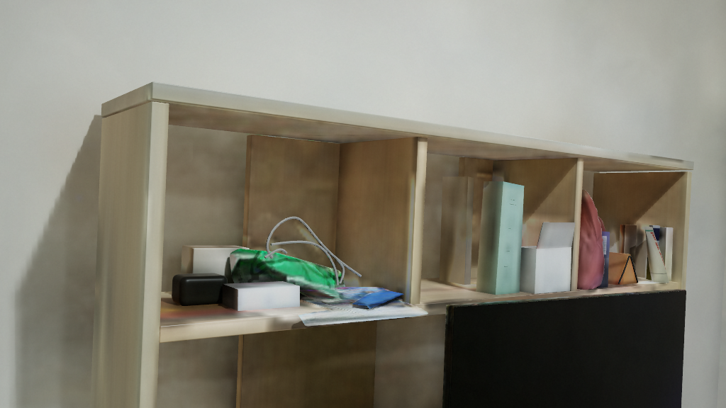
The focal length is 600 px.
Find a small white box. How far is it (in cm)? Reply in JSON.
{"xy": [231, 296], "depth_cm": 80.4}
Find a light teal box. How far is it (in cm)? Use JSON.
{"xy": [500, 244], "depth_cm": 103.9}
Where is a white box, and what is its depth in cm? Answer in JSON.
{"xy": [536, 271], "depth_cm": 107.1}
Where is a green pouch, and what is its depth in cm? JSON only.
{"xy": [244, 271], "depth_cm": 86.8}
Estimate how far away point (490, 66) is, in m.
1.327
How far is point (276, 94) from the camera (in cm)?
102.7
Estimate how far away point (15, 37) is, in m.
0.802
